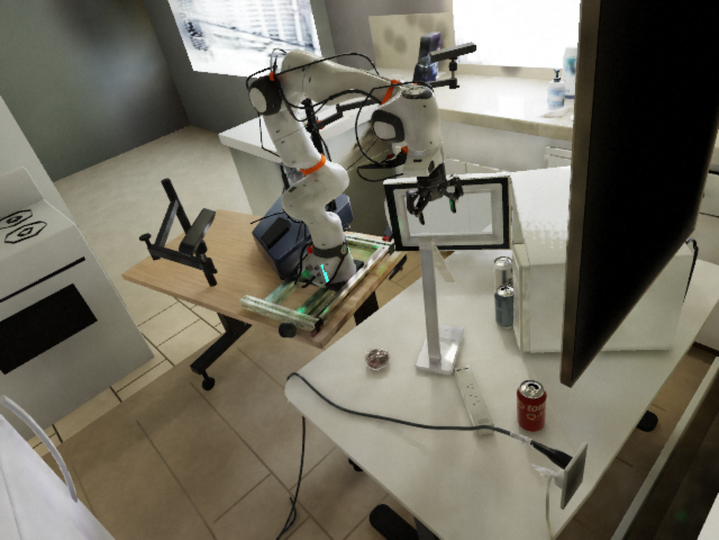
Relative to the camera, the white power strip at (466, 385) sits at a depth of 1.3 m.
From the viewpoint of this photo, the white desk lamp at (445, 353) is 1.4 m away.
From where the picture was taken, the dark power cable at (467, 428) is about 1.1 m away.
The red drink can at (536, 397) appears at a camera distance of 1.1 m.
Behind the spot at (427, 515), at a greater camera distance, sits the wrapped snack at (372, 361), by 0.4 m.
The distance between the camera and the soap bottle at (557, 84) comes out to 2.2 m.
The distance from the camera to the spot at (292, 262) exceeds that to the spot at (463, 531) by 0.8 m.
